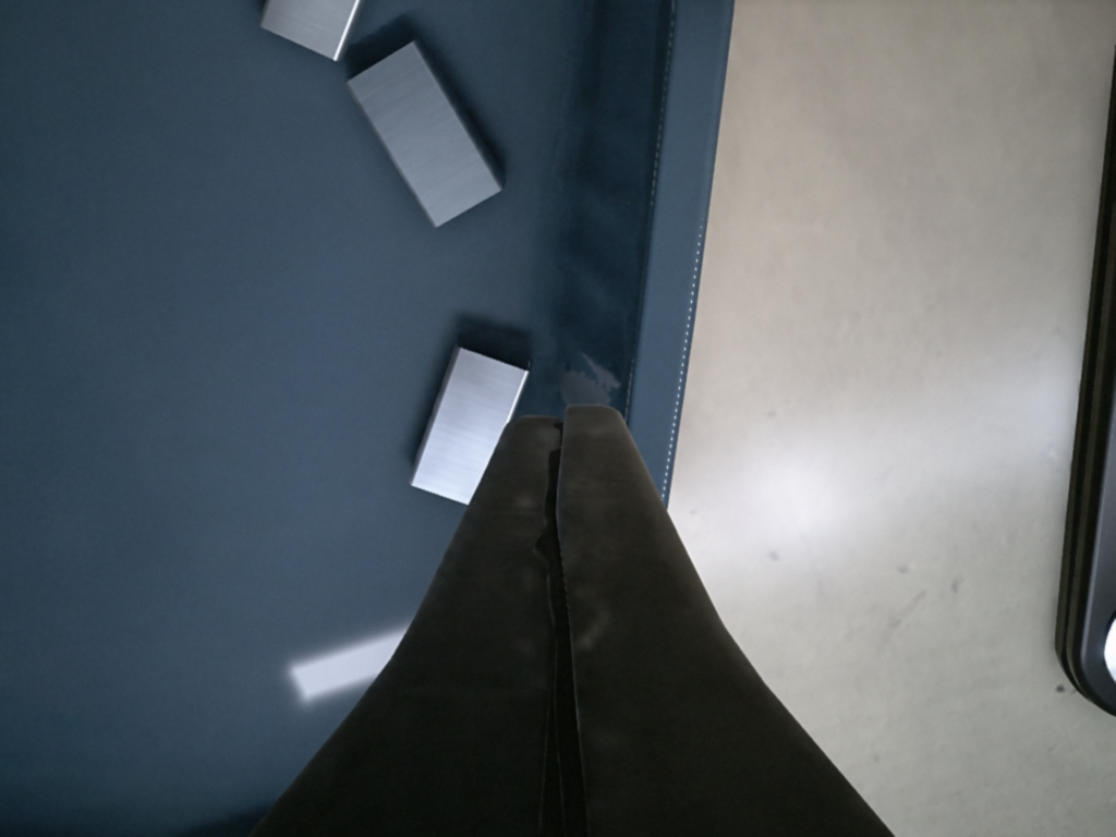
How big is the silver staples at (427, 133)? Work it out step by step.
True span ~ 2.6 cm
Edge pixels: (382, 59), (472, 207)
Span in pixels = sqrt((472 - 382)**2 + (207 - 59)**2) = 173 px
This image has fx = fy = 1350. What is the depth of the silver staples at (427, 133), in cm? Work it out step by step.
Distance from the camera = focal length * true span / span in pixels = 1350 * 2.6 / 173 = 20.3 cm
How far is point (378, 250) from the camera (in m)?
0.218
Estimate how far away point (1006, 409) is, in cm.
23.2
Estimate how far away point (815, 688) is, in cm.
25.4
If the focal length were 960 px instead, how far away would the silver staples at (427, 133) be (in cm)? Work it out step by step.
Distance from the camera = focal length * true span / span in pixels = 960 * 2.6 / 173 = 14.4 cm
